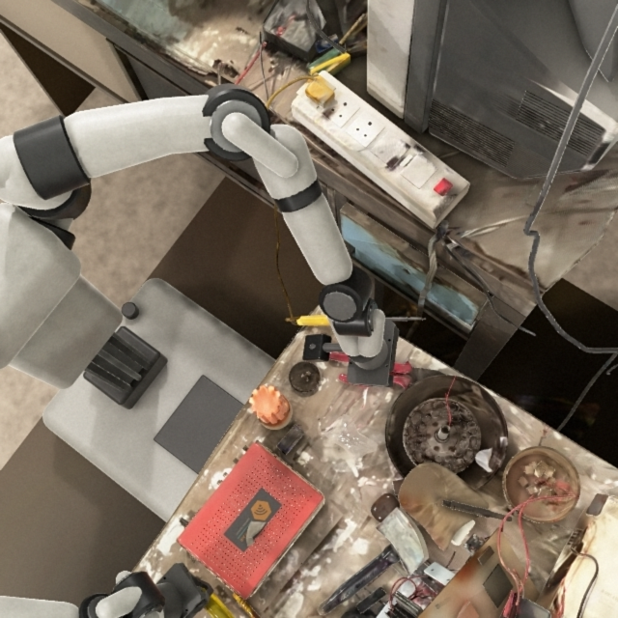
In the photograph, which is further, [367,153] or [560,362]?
[560,362]

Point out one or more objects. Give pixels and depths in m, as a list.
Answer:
- red perforated cover (269, 504): 1.342 m
- dark grey cable (589, 74): 0.794 m
- white power strip (319, 109): 1.325 m
- round dark metal housing (443, 440): 1.333 m
- orange ribbed cylinder (271, 410): 1.305 m

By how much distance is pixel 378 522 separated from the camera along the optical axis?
53.77 inches

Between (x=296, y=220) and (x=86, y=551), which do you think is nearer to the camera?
(x=296, y=220)

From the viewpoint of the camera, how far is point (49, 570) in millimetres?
2166

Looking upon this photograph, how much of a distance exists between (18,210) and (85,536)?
1.335 metres

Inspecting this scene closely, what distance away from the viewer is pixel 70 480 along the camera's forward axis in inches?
87.58

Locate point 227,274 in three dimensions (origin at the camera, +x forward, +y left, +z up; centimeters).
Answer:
(234.3, 22.9, 9.6)

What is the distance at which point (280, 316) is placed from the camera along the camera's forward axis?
7.534ft

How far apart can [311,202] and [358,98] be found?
33.5 cm

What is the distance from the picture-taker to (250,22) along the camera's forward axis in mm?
1425

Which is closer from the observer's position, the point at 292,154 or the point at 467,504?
the point at 292,154

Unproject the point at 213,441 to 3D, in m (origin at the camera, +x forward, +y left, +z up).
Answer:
(2.022, 0.231, -0.322)

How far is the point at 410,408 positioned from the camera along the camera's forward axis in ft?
4.582

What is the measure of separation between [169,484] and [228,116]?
4.045 feet

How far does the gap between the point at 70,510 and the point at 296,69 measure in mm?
1376

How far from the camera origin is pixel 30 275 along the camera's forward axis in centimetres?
105.0

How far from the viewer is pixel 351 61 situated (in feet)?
4.576
